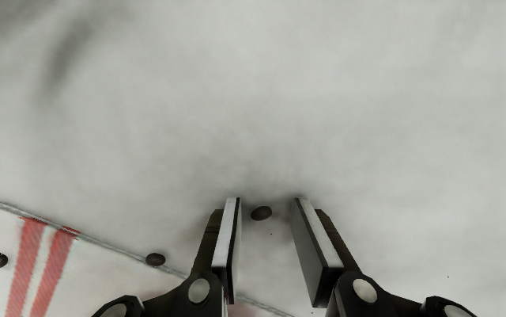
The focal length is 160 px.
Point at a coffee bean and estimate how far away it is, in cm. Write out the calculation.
Position in the image: (265, 211)
Edges: (251, 218), (271, 208)
Span in pixels = √((271 - 251)² + (218 - 208)²) = 22 px
True span ≈ 1.1 cm
Distance from the camera = focal length × true span / span in pixels = 160 × 1.1 / 22 = 8.0 cm
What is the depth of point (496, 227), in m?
0.093
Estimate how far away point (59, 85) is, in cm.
6.4
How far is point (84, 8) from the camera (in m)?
0.055
